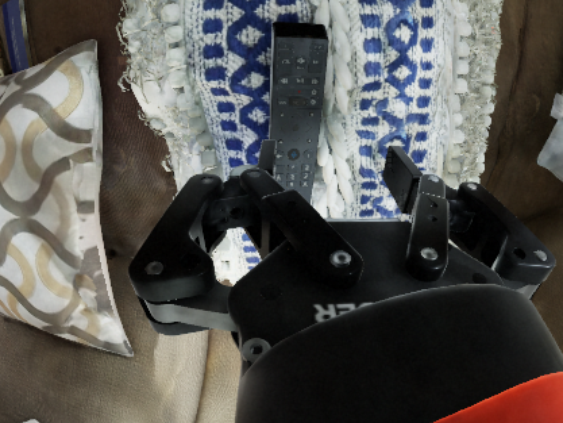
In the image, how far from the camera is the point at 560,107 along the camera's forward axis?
0.298 meters

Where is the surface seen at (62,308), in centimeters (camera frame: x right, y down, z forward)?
(-30.7, 15.0, 33.6)

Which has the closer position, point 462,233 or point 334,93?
point 462,233

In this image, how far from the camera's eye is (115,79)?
343mm

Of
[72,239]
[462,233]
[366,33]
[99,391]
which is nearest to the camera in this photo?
[462,233]

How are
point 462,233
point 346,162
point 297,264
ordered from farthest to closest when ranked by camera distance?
point 346,162 → point 462,233 → point 297,264

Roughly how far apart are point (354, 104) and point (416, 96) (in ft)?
0.209

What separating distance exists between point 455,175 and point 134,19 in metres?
0.379

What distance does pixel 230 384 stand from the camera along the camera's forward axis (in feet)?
1.235

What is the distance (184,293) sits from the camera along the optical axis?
3.00 inches

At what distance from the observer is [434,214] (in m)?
0.091

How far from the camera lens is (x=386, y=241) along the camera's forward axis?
3.58 inches

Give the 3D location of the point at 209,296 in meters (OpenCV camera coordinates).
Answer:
(-0.020, 0.024, 0.080)

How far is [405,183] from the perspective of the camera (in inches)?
5.34

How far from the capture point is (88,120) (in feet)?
1.032

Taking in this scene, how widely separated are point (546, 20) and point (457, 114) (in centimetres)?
33.6

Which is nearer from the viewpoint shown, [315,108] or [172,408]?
[315,108]

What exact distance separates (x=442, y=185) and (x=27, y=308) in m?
0.514

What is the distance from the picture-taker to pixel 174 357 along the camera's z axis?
41.2 centimetres

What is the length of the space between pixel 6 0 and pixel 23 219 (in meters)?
0.372

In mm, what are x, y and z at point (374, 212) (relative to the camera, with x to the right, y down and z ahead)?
(105, 3, 330)

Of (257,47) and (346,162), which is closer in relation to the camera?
(257,47)

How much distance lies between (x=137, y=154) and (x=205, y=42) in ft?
0.807
